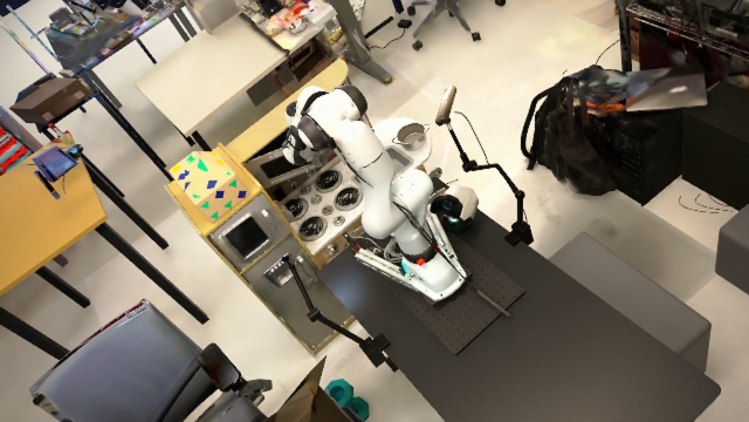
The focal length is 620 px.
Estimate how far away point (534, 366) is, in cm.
183.8
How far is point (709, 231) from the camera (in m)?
2.674
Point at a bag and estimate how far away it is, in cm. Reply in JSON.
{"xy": [578, 161], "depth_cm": 283.4}
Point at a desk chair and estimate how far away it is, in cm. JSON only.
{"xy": [465, 24], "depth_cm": 398.1}
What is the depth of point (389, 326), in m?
2.090
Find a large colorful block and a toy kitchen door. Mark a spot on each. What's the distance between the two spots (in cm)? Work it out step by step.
Large colorful block: at (226, 192), depth ~ 220.5 cm
Toy kitchen door: at (254, 220), depth ~ 232.5 cm
Gap across the image ~ 12.7 cm
Depth gap = 232.5 - 220.5 = 12.0 cm
Distance = sqrt(gap across the image**2 + depth gap**2) = sqrt(12.7**2 + 12.0**2) = 17.5 cm
